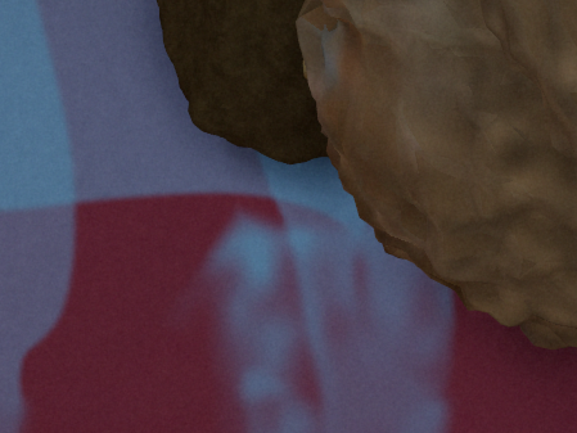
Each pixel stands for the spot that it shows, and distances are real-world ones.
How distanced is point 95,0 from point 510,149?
121 mm

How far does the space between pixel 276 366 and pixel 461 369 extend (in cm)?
3.5

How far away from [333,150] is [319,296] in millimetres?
60

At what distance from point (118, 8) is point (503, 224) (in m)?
0.116

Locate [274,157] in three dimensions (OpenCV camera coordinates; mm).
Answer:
(-3, -11, 370)

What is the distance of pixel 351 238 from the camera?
15.37 inches

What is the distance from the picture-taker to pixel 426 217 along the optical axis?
0.317 m

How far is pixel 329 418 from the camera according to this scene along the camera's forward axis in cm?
38.7

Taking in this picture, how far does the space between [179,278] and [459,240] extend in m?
0.091

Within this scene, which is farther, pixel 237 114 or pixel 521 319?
pixel 237 114

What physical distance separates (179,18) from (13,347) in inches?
2.75

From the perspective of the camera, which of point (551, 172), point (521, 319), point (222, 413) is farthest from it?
point (222, 413)

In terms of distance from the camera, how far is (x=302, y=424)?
15.23 inches

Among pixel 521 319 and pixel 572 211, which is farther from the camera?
pixel 521 319

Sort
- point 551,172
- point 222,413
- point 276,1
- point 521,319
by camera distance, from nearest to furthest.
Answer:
point 551,172, point 521,319, point 276,1, point 222,413

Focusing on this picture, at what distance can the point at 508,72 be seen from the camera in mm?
297

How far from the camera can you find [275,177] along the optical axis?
39.1cm

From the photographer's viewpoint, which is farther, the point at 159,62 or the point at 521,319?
the point at 159,62

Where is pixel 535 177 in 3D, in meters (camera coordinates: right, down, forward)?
(0.037, -0.006, 0.300)

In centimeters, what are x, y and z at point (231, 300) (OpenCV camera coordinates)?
(-1.1, 1.6, 38.9)

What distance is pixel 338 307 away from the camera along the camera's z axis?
0.389 meters

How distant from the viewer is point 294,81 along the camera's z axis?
35.4 centimetres

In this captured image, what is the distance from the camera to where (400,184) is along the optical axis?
1.029 feet
